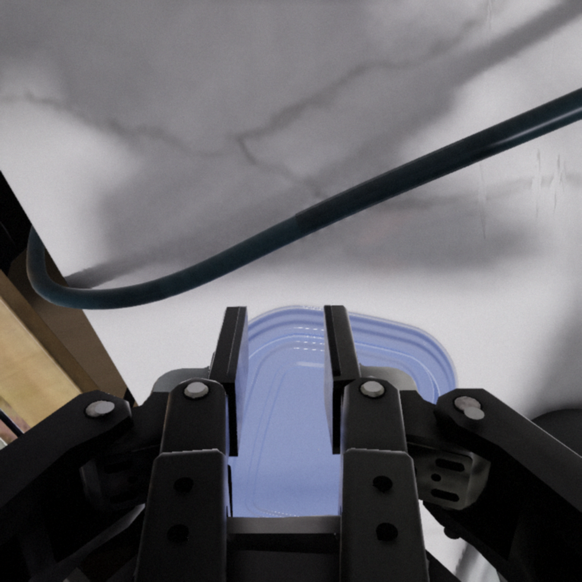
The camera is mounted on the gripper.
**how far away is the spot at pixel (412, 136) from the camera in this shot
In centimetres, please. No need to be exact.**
21

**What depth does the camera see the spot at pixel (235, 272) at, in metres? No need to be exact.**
0.24

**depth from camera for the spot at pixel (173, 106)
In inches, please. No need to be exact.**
8

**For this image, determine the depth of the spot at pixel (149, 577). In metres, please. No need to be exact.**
0.07

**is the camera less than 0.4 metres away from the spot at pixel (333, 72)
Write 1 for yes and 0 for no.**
1

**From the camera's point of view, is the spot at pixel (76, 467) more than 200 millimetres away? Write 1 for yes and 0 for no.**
0

